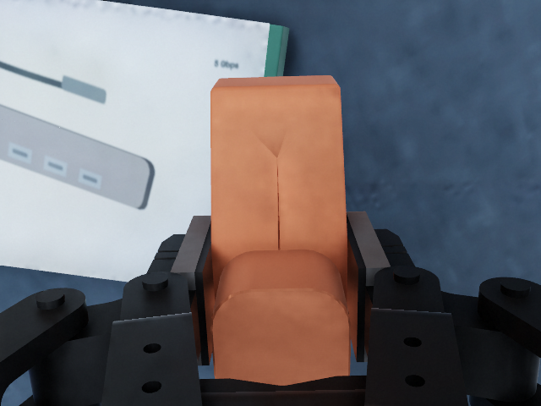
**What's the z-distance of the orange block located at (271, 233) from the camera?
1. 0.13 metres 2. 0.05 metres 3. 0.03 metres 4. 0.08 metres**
1

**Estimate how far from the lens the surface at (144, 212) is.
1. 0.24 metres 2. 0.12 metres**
1

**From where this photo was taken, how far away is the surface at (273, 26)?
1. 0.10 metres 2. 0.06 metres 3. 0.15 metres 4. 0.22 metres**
4

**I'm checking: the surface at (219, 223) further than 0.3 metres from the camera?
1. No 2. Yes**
1

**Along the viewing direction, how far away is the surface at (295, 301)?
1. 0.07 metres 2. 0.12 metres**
2

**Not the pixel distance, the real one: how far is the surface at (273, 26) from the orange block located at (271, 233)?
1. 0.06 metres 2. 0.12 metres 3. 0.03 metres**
2

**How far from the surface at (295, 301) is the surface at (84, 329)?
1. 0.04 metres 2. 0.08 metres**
1

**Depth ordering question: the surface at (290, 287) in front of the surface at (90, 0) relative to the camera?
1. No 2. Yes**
2

